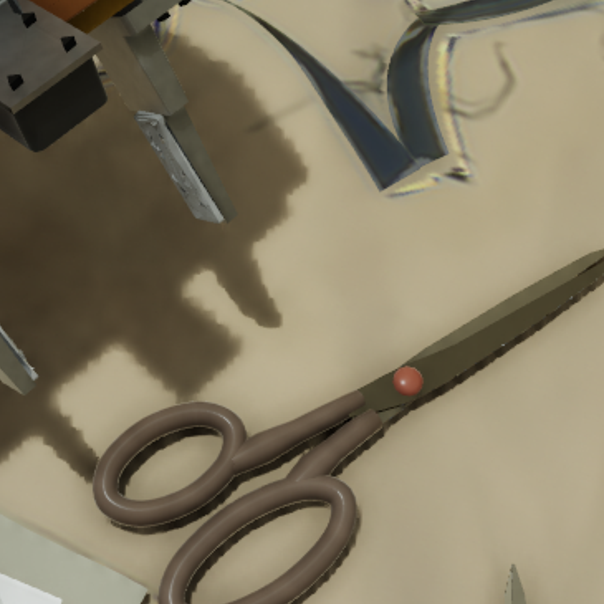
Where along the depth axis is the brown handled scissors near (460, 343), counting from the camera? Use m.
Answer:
0.443
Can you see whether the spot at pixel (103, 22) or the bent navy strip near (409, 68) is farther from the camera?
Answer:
bent navy strip near (409, 68)
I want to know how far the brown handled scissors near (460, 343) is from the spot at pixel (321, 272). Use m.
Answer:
0.056
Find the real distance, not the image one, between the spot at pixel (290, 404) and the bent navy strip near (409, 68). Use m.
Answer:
0.146
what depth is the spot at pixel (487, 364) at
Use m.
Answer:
0.447
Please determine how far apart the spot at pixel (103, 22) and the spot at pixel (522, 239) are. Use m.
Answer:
0.195
